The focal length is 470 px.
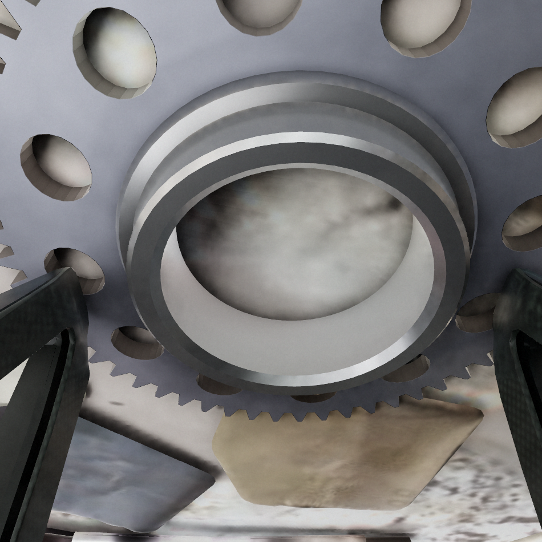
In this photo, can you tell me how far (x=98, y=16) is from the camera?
69 millimetres

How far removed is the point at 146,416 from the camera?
138 millimetres

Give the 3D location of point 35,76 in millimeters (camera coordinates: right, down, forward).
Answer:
(-35, -29, 70)

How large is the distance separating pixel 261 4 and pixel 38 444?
0.257ft

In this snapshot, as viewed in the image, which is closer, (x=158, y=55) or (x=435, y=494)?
(x=158, y=55)

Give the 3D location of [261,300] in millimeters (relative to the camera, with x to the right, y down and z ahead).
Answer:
(-2, 7, 106)

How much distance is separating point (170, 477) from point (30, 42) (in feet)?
0.432

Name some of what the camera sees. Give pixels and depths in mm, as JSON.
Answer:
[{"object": "toothed metal gear", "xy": [160, 134], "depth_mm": 72}]

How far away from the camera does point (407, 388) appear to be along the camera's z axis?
118 mm

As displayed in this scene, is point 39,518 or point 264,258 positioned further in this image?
point 264,258

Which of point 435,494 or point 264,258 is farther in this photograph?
point 435,494

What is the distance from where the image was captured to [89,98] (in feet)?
0.234

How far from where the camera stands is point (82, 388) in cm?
8.9

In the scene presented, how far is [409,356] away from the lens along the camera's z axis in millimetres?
89

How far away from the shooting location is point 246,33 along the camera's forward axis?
0.065 meters

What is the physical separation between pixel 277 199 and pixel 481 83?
3.8cm

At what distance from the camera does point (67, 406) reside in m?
0.084

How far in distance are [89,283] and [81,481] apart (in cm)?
8.8
